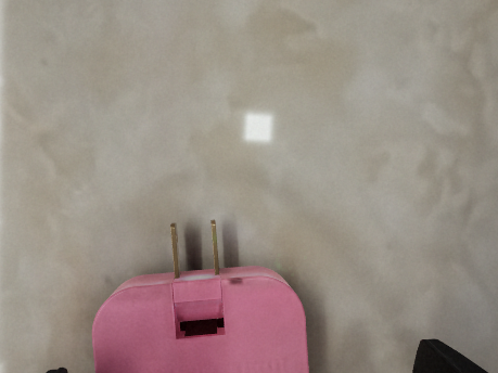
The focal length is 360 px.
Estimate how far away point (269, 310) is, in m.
0.110
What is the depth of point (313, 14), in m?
0.123
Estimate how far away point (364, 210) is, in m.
0.128
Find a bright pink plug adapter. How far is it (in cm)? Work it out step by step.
Position in the image: (149, 361)
Edge pixels: (93, 351), (305, 331)
Size in the image = sqrt((305 - 93)^2 + (351 - 331)^2) = 213 px
Actual size ≈ 6.4 cm
Depth = focal length * actual size / size in the image = 360 * 6.4 / 213 = 10.8 cm
